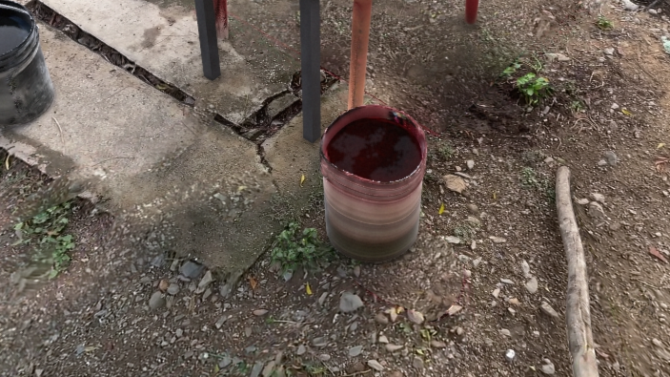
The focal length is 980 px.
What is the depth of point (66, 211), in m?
3.06
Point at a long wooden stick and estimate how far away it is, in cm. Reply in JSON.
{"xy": [568, 233], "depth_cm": 291.5}
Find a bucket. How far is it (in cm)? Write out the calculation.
Location: (380, 140)
Opposite edges: (368, 262), (374, 104)
Apparent span = √((374 − 368)² + (262 − 104)²) = 158 px
Actual span ≈ 47.1 cm
Depth = focal length × actual span ÷ apparent span = 980 × 47.1 ÷ 158 = 292.1 cm
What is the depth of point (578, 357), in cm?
240.2
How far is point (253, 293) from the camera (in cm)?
286.0
